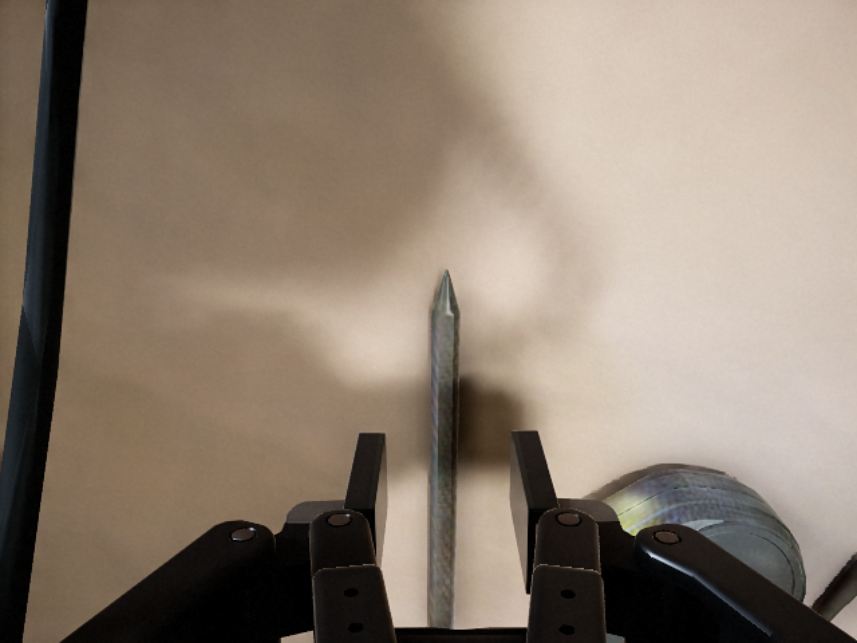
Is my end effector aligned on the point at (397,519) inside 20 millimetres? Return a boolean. false
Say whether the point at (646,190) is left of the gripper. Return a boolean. false
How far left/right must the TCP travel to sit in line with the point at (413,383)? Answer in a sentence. The horizontal offset in the image from the tool tip to the point at (413,383) is 10 millimetres left.
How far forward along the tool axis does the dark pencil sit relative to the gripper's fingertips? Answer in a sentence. The approach depth from the fingertips to the dark pencil is about 36 millimetres.
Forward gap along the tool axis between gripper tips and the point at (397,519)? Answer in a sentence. Measured along the approach axis, the fingertips are short of the point at (397,519) by 43 millimetres.
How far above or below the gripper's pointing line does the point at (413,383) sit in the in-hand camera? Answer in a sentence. In the wrist view, the vertical jog that puts the tool tip in line with the point at (413,383) is 6 millimetres up.
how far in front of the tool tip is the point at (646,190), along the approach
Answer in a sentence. The fingertips would draw level with the point at (646,190) after a forward move of 43 millimetres.
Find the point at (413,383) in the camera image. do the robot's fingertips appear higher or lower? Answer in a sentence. In the camera image, the robot's fingertips appear lower than the point at (413,383).
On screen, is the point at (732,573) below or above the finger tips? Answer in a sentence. In the picture, the point at (732,573) is below the finger tips.
